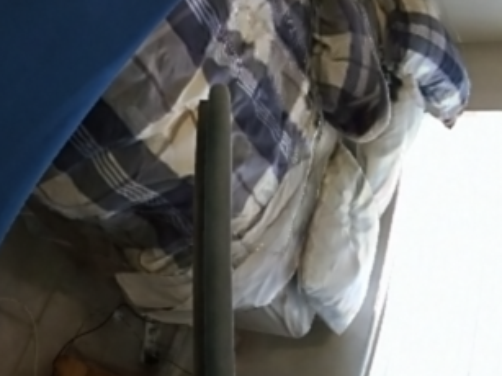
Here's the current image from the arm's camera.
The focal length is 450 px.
How far away does the white pillow at (354, 236) sit from the point where this was shot?
The camera is 110.1 cm from the white pillow at (354, 236).
What's the camera's distance to the plaid pillow at (329, 62)?
The depth is 107.9 cm.
How much does the white pillow at (354, 236) measure along its longest side?
That's around 42.1 cm.
